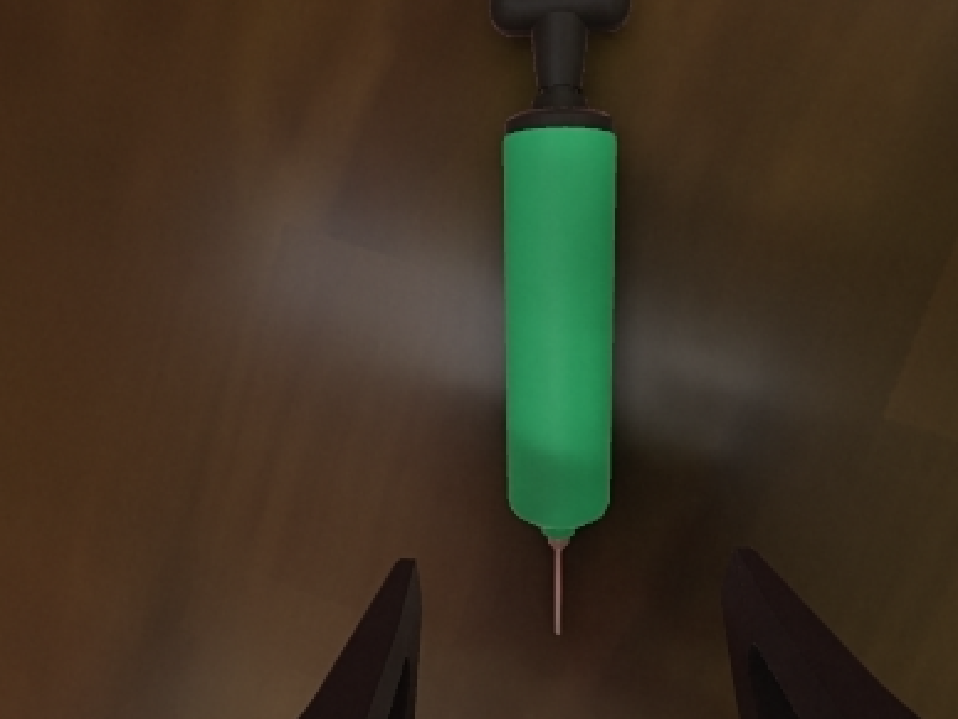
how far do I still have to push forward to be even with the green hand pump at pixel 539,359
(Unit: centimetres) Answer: About 6.6 cm.
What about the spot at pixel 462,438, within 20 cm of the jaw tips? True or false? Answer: True.
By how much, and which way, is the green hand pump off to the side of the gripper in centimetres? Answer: Left 0.4 cm.
